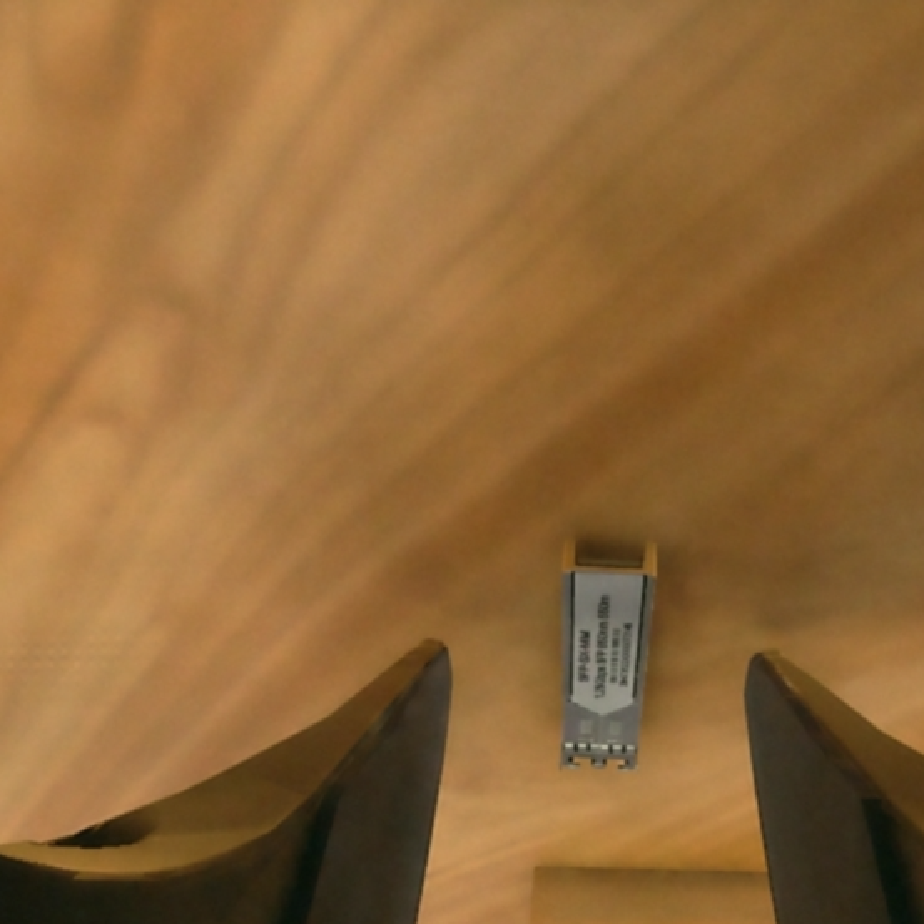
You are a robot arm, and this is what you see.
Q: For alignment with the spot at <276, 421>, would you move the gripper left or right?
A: left
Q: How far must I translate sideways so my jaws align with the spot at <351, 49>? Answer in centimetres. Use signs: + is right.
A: -2.4
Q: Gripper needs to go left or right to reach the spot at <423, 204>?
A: left
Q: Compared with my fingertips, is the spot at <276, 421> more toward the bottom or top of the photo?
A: top
